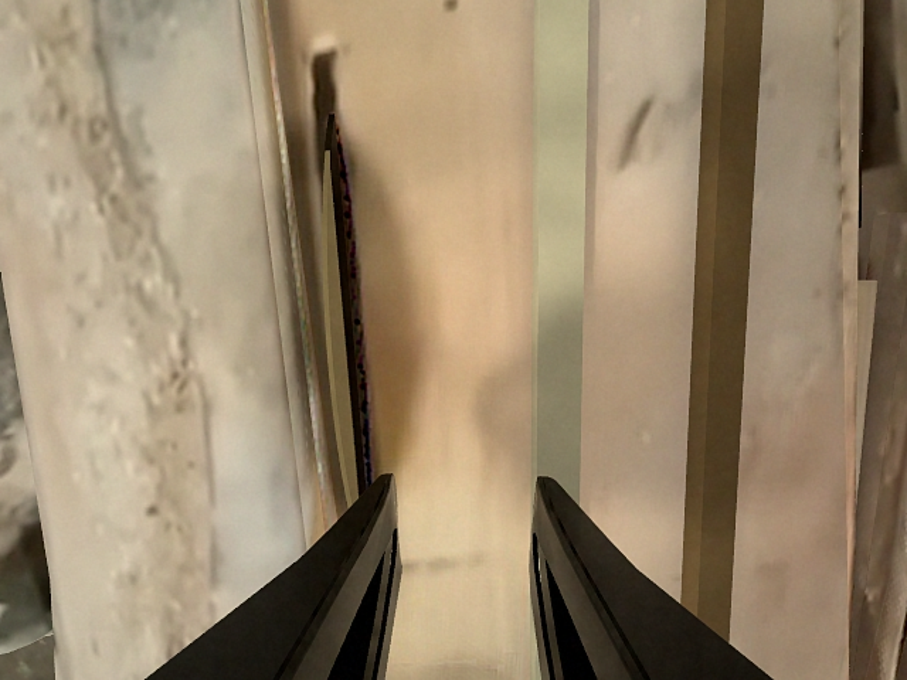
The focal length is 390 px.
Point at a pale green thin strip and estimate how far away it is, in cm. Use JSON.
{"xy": [553, 87], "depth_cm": 11.6}
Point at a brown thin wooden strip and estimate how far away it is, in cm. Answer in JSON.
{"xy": [733, 112], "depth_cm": 11.6}
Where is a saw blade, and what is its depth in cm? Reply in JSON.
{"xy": [355, 482], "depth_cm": 12.5}
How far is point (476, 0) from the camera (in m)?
0.124
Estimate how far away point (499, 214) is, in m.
0.129
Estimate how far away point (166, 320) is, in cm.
12.0
